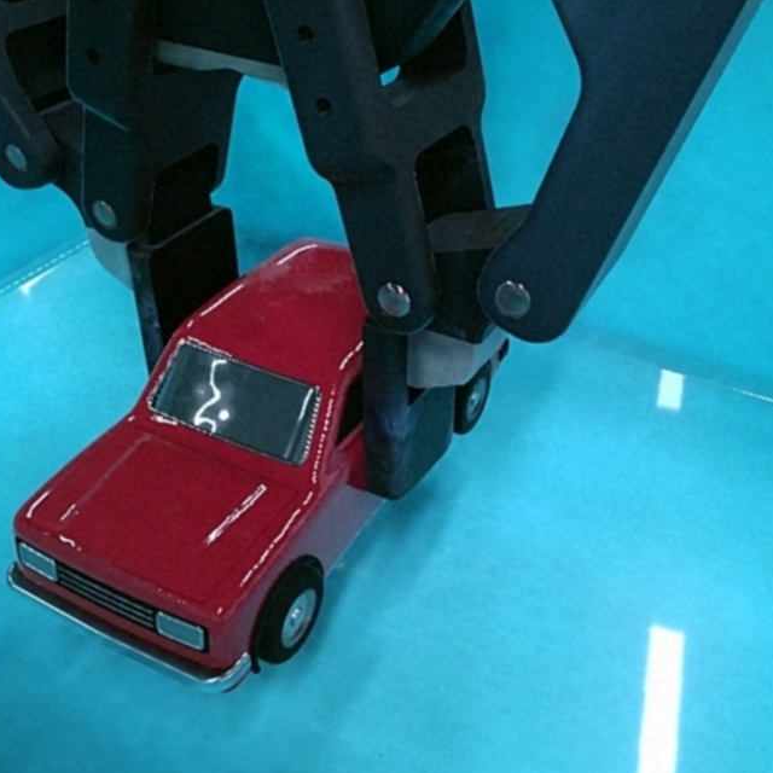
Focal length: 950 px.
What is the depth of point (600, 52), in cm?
10.7
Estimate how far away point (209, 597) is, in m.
0.138
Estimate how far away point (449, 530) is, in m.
0.212
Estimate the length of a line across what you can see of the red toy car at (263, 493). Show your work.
Actual size ≈ 4.6 cm
Opposite edges: (143, 387), (339, 560)
Size in pixels = √((339 - 143)² + (560 - 387)²) = 261 px
